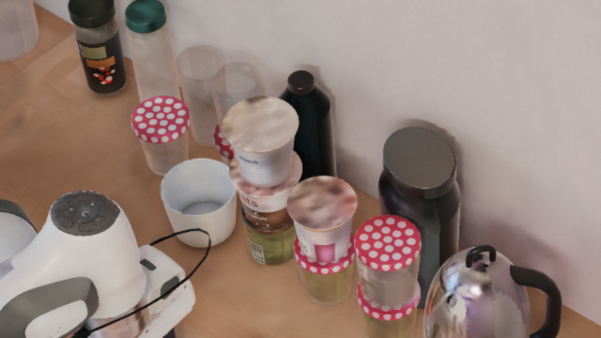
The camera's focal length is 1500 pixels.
- How far does the camera sit from the oatmeal tub at (319, 196)?
(A) 1.81 m (B) 2.67 m
- A
- Before the grasp: does the oatmeal tub at (319, 196) fit within a 0.05 m grip aperture?
(A) Yes (B) No
- B
